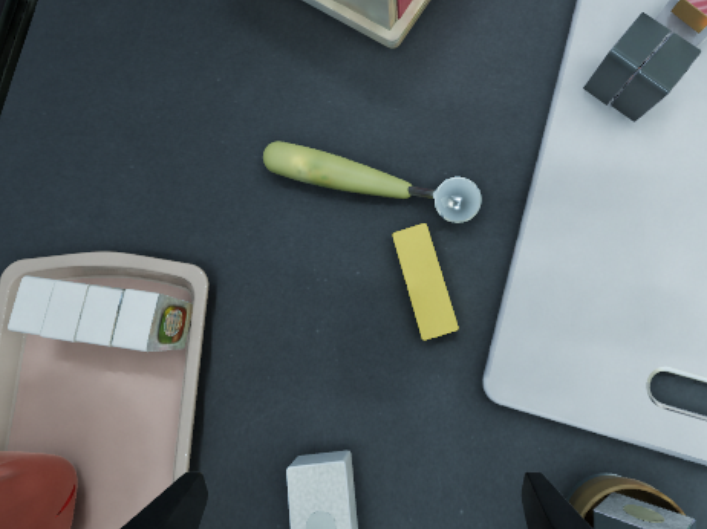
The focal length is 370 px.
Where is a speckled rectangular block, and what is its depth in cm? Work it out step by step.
Location: (328, 494)
Opposite edges: (290, 525), (356, 521)
Apparent span = sqrt((356 - 290)**2 + (525 - 521)**2) = 66 px
Actual span ~ 3.8 cm
Depth = focal length * actual span / apparent span = 370 * 3.8 / 66 = 21.3 cm
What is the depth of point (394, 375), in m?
0.249
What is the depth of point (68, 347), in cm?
25.8
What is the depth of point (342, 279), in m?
0.260
